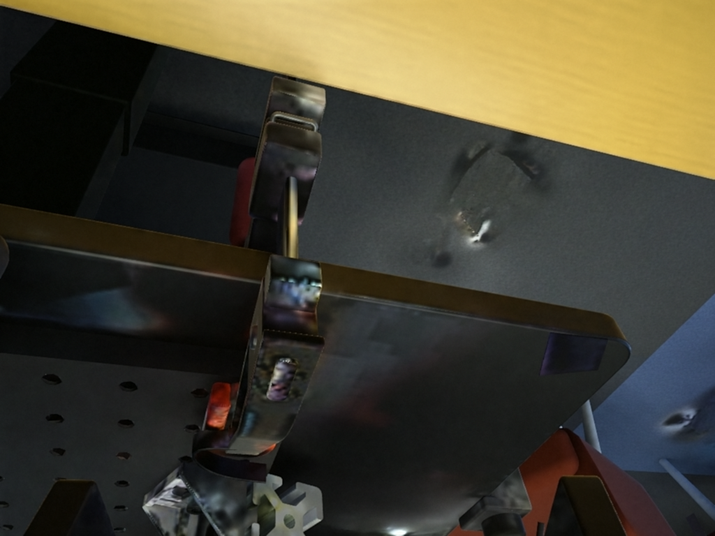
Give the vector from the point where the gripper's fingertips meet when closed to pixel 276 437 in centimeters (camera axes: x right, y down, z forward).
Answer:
(-2.0, 1.2, 5.2)

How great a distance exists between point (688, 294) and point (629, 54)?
4.999 feet

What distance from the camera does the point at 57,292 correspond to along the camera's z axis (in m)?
0.179

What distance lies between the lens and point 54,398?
197 mm

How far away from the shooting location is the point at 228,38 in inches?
8.59

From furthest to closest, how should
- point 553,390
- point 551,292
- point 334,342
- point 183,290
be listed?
point 551,292
point 553,390
point 334,342
point 183,290

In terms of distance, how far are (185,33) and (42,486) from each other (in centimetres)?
20.5

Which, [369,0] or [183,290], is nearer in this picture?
[183,290]

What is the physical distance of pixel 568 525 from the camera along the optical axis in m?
0.095

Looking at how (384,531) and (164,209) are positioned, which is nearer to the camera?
(384,531)

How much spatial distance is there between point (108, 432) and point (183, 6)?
6.71 inches

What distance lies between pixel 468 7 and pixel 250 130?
87.8 centimetres

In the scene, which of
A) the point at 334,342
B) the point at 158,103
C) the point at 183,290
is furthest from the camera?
the point at 158,103

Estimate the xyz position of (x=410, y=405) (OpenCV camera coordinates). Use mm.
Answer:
(24, 63, 247)

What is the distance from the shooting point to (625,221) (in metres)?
1.304

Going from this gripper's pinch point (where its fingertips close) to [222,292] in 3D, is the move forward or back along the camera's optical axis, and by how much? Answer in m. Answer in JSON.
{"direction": "forward", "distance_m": 0.071}

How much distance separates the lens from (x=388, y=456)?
0.278 m

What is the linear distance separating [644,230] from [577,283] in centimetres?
20.8

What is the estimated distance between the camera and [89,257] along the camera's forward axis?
170 mm

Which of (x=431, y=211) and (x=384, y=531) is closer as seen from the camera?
(x=384, y=531)

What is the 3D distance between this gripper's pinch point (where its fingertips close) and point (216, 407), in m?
0.088

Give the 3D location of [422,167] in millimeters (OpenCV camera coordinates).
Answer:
(139, -213, 1141)

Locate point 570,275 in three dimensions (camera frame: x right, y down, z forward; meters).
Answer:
(0.559, 0.019, 1.414)

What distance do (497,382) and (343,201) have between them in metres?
0.964

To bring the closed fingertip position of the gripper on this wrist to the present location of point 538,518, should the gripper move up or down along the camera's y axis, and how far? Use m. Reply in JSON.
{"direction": "down", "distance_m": 0.606}

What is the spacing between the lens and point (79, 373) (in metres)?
0.189

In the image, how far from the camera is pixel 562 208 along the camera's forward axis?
1256 mm
